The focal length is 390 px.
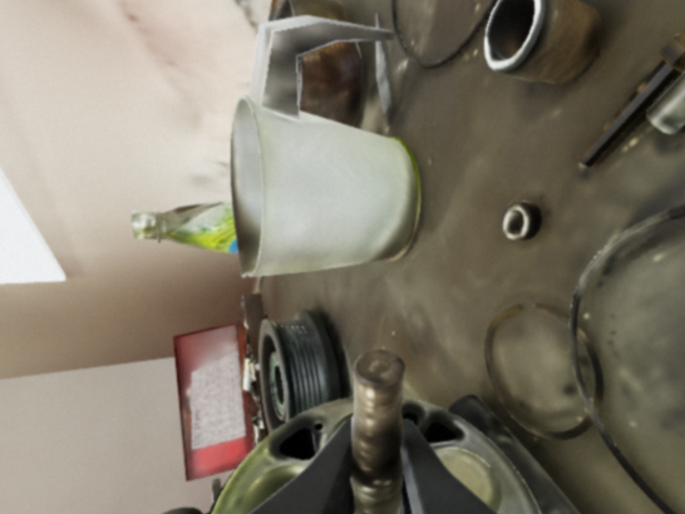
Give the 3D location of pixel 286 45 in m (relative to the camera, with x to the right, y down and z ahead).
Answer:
(-0.021, -0.084, 0.175)

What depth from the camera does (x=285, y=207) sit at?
0.178 m

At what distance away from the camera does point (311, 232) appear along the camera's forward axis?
0.621 ft

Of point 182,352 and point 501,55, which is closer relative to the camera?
point 501,55

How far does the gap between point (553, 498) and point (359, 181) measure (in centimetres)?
15.6

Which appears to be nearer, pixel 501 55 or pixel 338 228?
pixel 501 55

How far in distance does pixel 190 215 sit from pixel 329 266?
0.172 m

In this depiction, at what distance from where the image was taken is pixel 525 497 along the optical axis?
0.362ft

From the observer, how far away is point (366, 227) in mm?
202

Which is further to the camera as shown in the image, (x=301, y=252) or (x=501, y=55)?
(x=301, y=252)

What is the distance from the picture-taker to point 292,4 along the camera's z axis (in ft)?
0.883

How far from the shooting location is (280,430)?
141 millimetres

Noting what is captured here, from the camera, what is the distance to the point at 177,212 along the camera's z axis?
0.341 m

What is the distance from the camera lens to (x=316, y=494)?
0.064 meters

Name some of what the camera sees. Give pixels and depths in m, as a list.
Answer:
- thin dark ring [565,434]: 0.125 m
- yellow green bottle [205,231]: 0.338 m
- white measuring jug [300,179]: 0.180 m
- dark bolt [671,67]: 0.097 m
- brown metal socket [550,28]: 0.112 m

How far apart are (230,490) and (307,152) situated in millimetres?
139

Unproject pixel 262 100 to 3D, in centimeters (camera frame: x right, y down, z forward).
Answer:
(-3.2, -6.5, 18.3)

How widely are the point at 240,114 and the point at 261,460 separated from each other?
175 mm
